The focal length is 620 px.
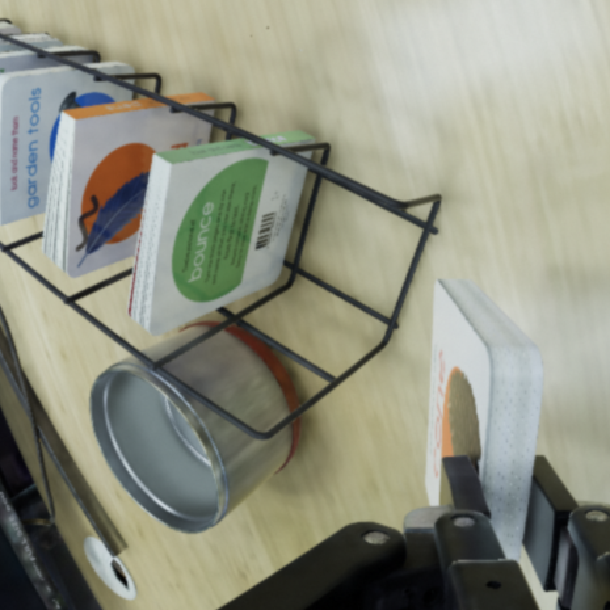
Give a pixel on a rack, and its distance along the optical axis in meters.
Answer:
(158,365), 0.282 meters

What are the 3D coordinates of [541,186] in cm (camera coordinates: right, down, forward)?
(10.5, -5.4, 26.0)

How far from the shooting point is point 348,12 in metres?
0.285

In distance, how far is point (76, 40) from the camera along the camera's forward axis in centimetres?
40.7

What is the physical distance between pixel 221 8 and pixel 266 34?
1.50 inches

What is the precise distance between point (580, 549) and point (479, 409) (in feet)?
0.154

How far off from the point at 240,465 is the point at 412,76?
22.5 centimetres

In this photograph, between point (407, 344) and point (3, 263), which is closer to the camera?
point (407, 344)

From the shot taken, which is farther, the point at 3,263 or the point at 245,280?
the point at 3,263

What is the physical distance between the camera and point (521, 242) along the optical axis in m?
0.274

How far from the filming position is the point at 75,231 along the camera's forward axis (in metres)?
0.305

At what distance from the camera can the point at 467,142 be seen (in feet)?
0.898

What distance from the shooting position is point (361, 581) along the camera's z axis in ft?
0.337

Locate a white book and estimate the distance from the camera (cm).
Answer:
(203,239), 28.5 cm

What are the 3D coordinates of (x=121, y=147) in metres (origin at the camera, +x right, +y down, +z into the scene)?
(-0.095, -0.081, 0.304)

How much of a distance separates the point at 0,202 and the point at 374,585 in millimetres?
319

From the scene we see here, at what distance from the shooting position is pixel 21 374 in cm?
59.1

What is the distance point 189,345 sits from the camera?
0.297 metres
